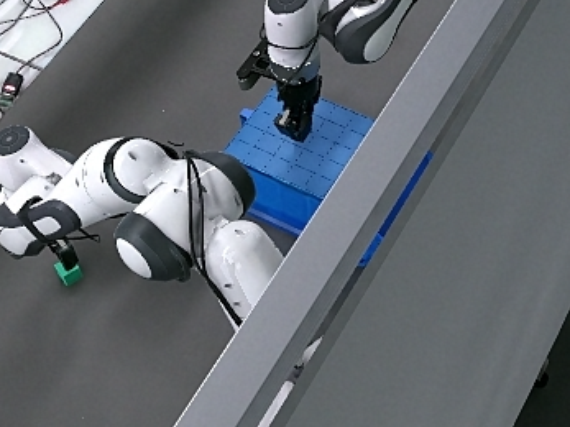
Question: Give the depth of the spot at (89, 381) relative to the camera.
Answer: Roughly 2.14 m

Question: camera-to-spot at (239, 22) minus camera-to-spot at (519, 248)?
Answer: Roughly 1.12 m

Question: Estimate the real-world distance between the spot at (519, 248) and the spot at (110, 350).
Answer: Roughly 0.95 m

